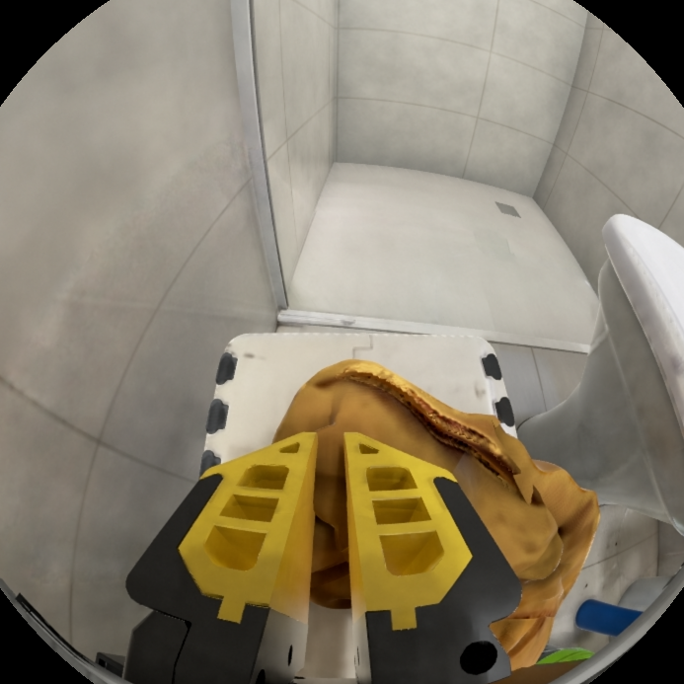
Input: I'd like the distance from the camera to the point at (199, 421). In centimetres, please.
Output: 30.8
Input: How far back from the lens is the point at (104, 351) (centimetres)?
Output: 15.6
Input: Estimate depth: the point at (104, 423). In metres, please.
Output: 0.154
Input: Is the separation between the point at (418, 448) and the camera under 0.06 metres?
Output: nope
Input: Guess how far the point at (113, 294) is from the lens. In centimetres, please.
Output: 16.0
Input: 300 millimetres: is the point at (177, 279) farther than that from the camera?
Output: nope
